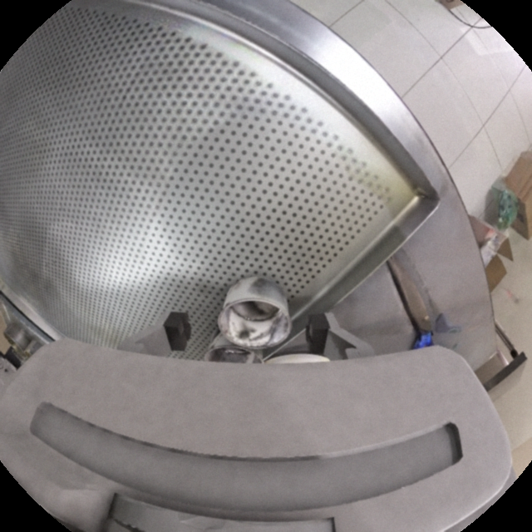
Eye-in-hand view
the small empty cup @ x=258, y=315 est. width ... 4 cm
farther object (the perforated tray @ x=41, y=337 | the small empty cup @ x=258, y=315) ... the perforated tray
